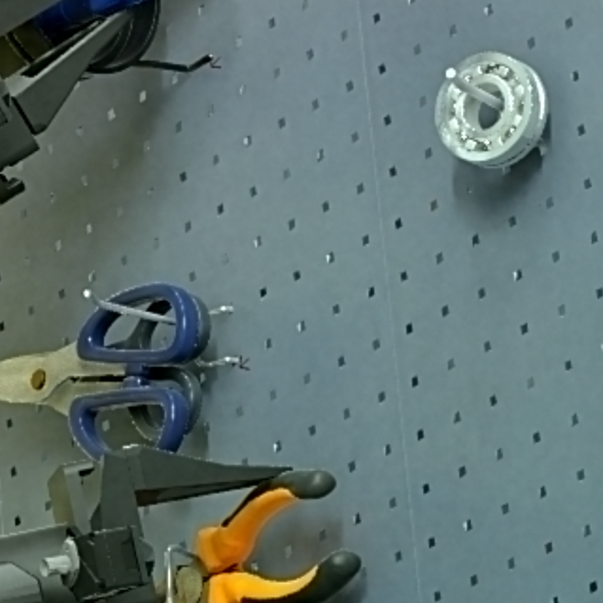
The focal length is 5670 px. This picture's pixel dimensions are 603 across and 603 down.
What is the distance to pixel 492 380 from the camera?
2396 millimetres

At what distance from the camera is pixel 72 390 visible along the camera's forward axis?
2574 millimetres

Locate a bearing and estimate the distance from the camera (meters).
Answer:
(534, 104), 2.368 meters

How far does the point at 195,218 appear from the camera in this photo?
257.5 centimetres

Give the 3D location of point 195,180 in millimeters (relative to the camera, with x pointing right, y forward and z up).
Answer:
(-48, 2579, 55)

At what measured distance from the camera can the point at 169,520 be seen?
8.396ft

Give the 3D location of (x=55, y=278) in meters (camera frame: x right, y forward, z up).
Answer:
(-0.115, 2.653, 0.011)

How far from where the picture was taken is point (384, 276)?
2462mm

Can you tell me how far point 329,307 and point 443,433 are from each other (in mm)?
103

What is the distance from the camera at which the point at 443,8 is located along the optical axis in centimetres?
245.6

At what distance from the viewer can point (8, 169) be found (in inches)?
106.13

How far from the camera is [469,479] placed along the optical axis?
2399mm

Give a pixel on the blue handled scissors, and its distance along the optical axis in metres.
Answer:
(29, 382), 2.598 metres

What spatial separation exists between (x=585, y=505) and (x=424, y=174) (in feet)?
0.623
